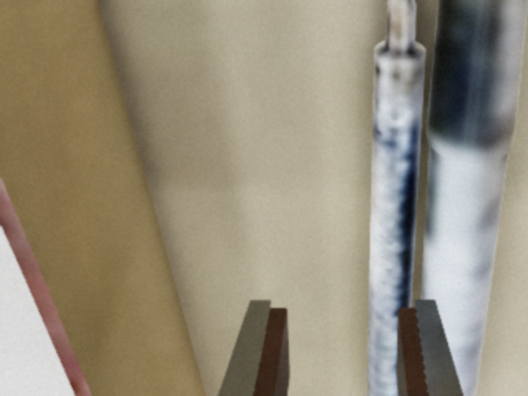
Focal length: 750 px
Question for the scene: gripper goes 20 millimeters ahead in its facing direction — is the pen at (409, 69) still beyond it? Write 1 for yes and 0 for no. 1
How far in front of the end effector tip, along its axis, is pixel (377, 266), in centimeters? 5 centimeters.
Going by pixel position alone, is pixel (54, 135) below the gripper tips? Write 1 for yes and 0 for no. 0.
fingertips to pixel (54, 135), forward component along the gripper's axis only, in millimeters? 5 millimeters from the fingertips.
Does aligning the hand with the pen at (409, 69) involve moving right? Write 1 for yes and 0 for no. 1
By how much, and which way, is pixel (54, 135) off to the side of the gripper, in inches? 2 inches to the left, approximately.
